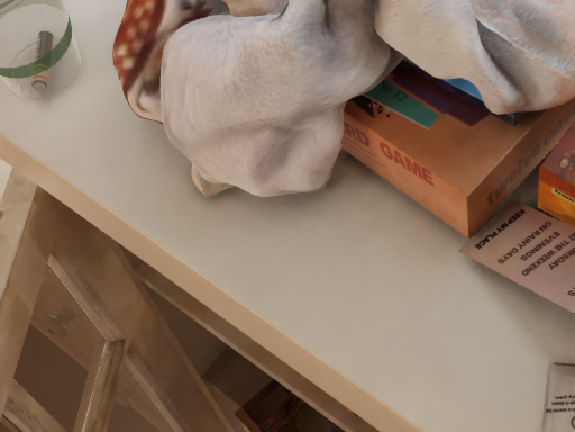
[request] 90cm: is the bookmark @ x=542, y=241 farther than that from the camera?
A: Yes
B: No
[reply] B
[request] Measure how far the spot at x=554, y=294 and the bookmark @ x=542, y=241 are from each other.
A: 4.0cm
B: 8.6cm
[reply] A
[request] How far away does the spot at x=554, y=294 sit from the point where this was shot?
A: 29.6cm
B: 15.4cm
C: 8.1cm
D: 56.7cm
[reply] D
[request] Please tell me the depth of the spot at x=262, y=213 as seen from the camera.
A: 13.9cm
B: 30.2cm
C: 6.4cm
D: 65.4cm
[reply] D
[request] I need to know which of the spot at x=201, y=316 and the spot at x=396, y=420 is farther from the camera.
A: the spot at x=396, y=420
B: the spot at x=201, y=316
[reply] B
[request] How far off is the spot at x=402, y=343 from whoever took this picture?
A: 59.9cm
B: 36.5cm
[reply] A
[request] Does the spot at x=551, y=29 sit beyond the 40cm mark from the camera?
A: No
B: Yes
[reply] B
